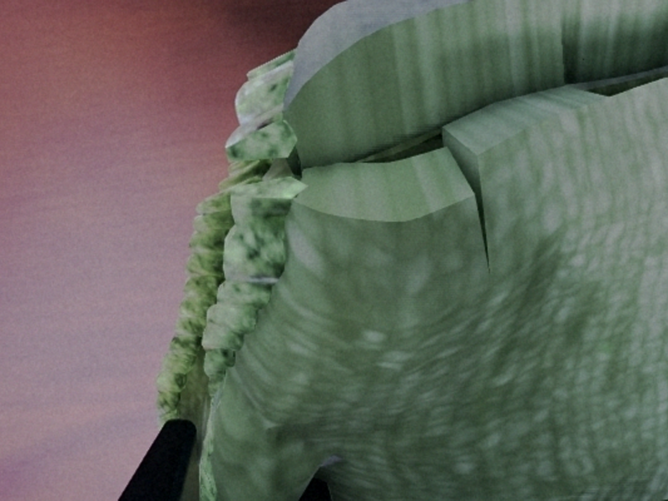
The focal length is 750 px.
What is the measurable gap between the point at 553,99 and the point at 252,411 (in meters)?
0.045

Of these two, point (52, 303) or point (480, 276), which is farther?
point (52, 303)

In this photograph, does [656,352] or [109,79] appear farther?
[109,79]

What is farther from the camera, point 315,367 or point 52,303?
point 52,303

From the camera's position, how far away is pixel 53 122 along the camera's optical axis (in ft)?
0.790

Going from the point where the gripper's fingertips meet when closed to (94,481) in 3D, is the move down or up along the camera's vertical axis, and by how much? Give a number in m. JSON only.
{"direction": "down", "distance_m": 0.058}

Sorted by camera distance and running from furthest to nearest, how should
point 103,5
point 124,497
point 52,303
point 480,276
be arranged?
1. point 52,303
2. point 103,5
3. point 124,497
4. point 480,276

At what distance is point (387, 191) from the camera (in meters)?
0.069

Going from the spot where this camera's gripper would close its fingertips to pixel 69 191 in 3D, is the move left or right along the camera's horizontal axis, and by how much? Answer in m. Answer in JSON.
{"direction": "left", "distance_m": 0.074}

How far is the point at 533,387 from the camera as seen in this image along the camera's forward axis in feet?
0.250

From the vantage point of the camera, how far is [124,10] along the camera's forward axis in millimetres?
235

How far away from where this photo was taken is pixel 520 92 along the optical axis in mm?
76

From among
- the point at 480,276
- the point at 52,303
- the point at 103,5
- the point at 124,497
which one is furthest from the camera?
the point at 52,303

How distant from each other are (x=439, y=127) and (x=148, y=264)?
197mm

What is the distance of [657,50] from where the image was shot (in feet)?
0.265

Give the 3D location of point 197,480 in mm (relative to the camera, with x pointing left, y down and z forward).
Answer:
(19, 32, 103)

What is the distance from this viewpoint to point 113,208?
25.1 centimetres

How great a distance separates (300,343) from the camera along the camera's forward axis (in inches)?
2.84

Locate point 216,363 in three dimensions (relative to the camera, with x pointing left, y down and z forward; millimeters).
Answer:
(13, 13, 84)

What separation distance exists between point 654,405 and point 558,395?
0.012 meters

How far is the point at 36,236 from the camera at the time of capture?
0.820 feet

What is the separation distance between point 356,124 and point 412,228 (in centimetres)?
1.4

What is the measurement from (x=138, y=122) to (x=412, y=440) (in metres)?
0.190

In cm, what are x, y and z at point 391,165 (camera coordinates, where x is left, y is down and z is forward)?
(-0.6, -0.8, 7.3)

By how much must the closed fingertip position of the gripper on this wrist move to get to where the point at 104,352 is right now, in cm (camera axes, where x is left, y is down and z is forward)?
(6.8, 0.8, 15.6)

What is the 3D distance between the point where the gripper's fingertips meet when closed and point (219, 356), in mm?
31
